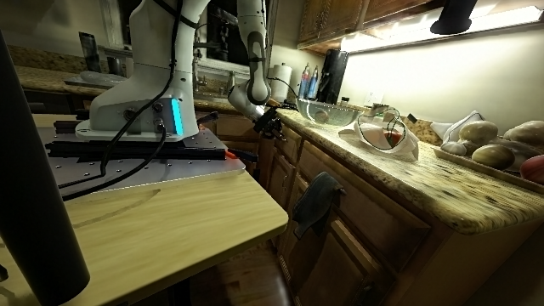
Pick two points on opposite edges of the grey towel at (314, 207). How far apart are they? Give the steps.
Physical size ≈ 13.0 cm
Edges: (298, 199), (329, 214)
Apparent size = sqrt((329 - 298)^2 + (214 - 199)^2) = 34 px
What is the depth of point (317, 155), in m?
0.65
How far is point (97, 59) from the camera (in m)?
1.05
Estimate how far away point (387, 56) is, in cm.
105.9
